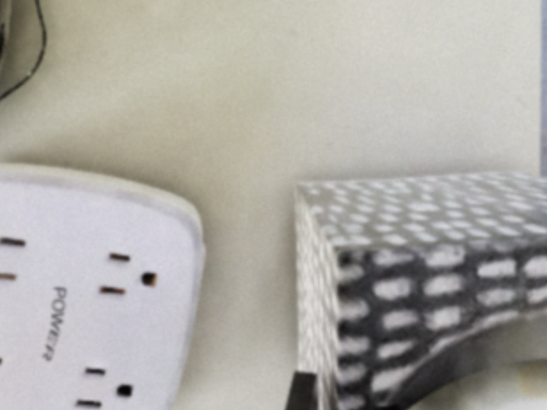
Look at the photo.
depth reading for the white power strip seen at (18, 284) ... 27.1cm
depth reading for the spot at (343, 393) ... 18.4cm
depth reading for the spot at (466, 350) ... 18.4cm
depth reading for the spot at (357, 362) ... 18.2cm
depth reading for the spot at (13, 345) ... 27.5cm
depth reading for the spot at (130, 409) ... 28.3cm
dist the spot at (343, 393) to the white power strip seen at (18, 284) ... 14.4cm
